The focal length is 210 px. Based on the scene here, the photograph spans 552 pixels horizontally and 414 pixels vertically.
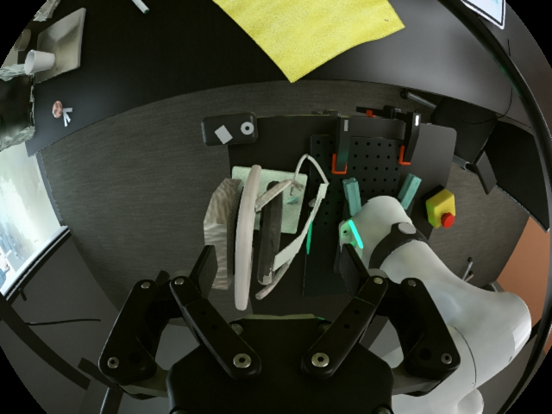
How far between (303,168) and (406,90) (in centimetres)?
116.1

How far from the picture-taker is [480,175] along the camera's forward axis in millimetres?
622

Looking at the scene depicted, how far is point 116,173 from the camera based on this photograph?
4.208 ft

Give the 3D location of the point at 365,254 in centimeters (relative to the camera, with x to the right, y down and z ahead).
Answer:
(16.8, 8.8, 37.0)

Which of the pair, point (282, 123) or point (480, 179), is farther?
point (480, 179)

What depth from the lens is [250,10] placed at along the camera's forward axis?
346 millimetres

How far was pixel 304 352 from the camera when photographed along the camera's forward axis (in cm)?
6.5

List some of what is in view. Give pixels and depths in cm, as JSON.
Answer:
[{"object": "black rounded box", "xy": [240, 123], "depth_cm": 34.1}, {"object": "emergency stop button", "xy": [442, 203], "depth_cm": 38.6}]

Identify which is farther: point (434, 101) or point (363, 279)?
point (434, 101)

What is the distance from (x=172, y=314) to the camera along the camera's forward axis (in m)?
0.094

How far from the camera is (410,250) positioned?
0.923 ft

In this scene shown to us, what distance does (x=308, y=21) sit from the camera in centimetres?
36.2

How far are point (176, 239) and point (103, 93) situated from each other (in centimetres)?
132.5

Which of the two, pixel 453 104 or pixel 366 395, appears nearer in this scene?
pixel 366 395

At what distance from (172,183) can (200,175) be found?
220mm

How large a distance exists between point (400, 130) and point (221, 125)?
0.358 m

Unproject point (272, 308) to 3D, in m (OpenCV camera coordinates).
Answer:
(-0.012, 0.324, 0.629)

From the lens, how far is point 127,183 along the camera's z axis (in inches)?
52.09
